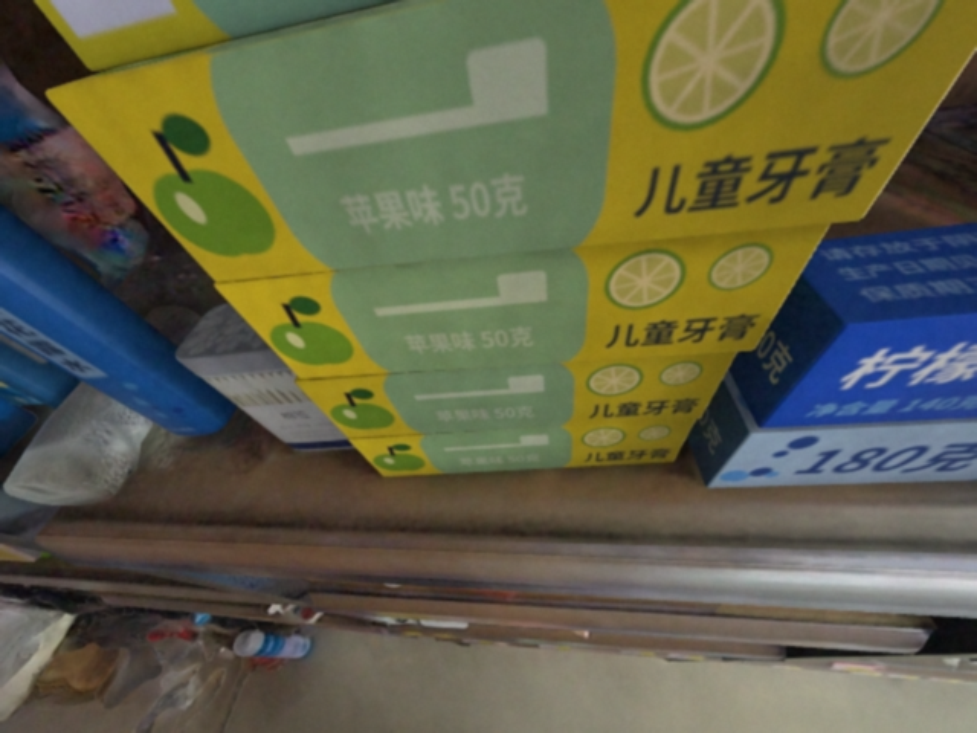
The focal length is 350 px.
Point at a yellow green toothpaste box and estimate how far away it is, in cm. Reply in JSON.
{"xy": [451, 411], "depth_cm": 13.5}
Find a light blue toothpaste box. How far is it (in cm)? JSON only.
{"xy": [731, 445], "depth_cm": 13.1}
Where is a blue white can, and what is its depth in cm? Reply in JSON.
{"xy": [289, 648], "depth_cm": 118.4}
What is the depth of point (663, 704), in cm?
104.8
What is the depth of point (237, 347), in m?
0.14
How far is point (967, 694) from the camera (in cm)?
96.7
